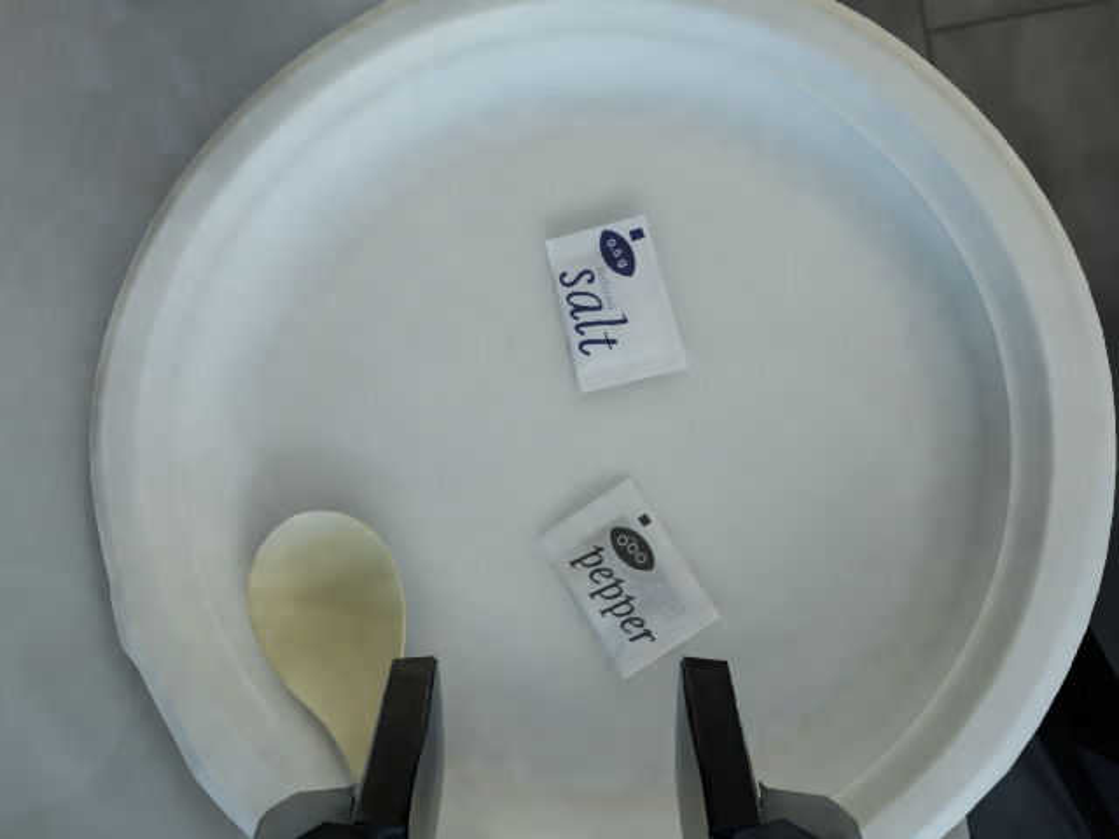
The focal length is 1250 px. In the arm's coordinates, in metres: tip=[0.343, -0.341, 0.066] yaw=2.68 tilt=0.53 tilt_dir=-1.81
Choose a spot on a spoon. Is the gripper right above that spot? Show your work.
Spoon: pixel (320, 574)
Spot straight below the gripper: (614, 664)
Gap right in the image ≈ -0.070 m
Gap up in the image ≈ 0.021 m
Image right, in the arm's axes = (cos(yaw), sin(yaw)) = (cos(2.68), sin(2.68)) = (-0.895, 0.445)
Image up, in the arm's axes = (-sin(yaw), cos(yaw)) = (-0.445, -0.895)
Move = gap right × image right + gap up × image up = -0.070 × (-0.895, 0.445) + 0.021 × (-0.445, -0.895) = (0.053, -0.050) m
Target = tip + move = (0.343, -0.341) + (0.053, -0.050) = (0.396, -0.391) m
Length of the move = √(0.053² + (-0.050)²) = 0.073 m
Lined up (within 0.02 m)? 0.073 ≥ 0.02, so no
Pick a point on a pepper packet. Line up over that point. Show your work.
Pepper packet: pixel (632, 589)
Spot straight below the gripper: (614, 664)
Gap right in the image ≈ 0.004 m
Gap up in the image ≈ 0.017 m
Image right, in the arm's axes = (cos(yaw), sin(yaw)) = (cos(2.68), sin(2.68)) = (-0.895, 0.445)
Image up, in the arm's axes = (-sin(yaw), cos(yaw)) = (-0.445, -0.895)
Move = gap right × image right + gap up × image up = 0.004 × (-0.895, 0.445) + 0.017 × (-0.445, -0.895) = (-0.011, -0.013) m
Target = tip + move = (0.343, -0.341) + (-0.011, -0.013) = (0.332, -0.354) m
Length of the move = √((-0.011)² + (-0.013)²) = 0.017 m
Lined up before the move (within 0.02 m)? 0.017 < 0.02, so yes
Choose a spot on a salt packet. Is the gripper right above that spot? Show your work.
Salt packet: pixel (602, 289)
Spot straight below the gripper: (614, 664)
Gap right in the image ≈ -0.003 m
Gap up in the image ≈ 0.088 m
Image right, in the arm's axes = (cos(yaw), sin(yaw)) = (cos(2.68), sin(2.68)) = (-0.895, 0.445)
Image up, in the arm's axes = (-sin(yaw), cos(yaw)) = (-0.445, -0.895)
Move = gap right × image right + gap up × image up = -0.003 × (-0.895, 0.445) + 0.088 × (-0.445, -0.895) = (-0.036, -0.080) m
Target = tip + move = (0.343, -0.341) + (-0.036, -0.080) = (0.307, -0.421) m
Length of the move = √((-0.036)² + (-0.080)²) = 0.088 m
Lined up (within 0.02 m)? 0.088 ≥ 0.02, so no
